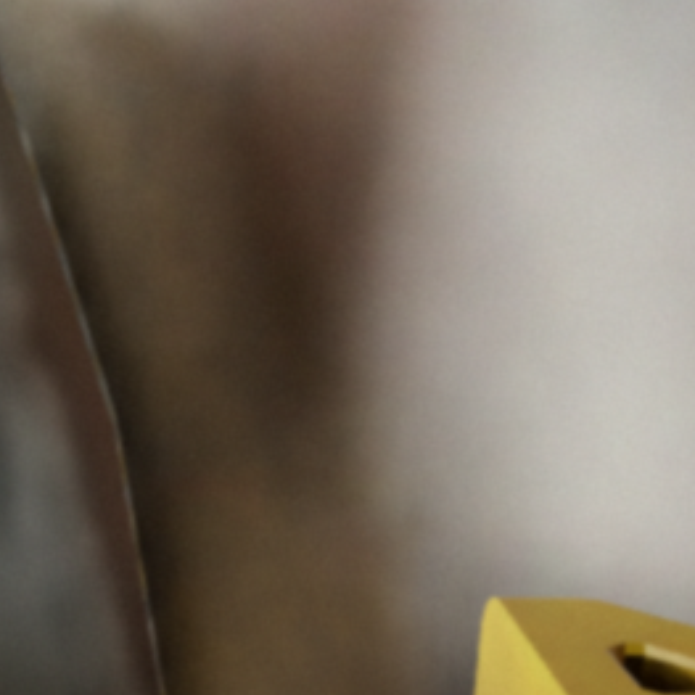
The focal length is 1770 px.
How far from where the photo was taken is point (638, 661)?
0.084 m

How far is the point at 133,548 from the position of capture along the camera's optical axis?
0.317ft

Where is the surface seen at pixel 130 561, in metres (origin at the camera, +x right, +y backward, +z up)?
(-0.012, -0.097, -0.012)

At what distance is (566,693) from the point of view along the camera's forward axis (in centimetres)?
7.7

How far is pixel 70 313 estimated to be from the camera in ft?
0.314

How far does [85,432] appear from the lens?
0.315 ft

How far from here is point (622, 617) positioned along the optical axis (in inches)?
3.43

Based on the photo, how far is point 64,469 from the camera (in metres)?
0.096

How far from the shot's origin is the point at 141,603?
0.318ft

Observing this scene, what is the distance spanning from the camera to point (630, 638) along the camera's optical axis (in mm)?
84
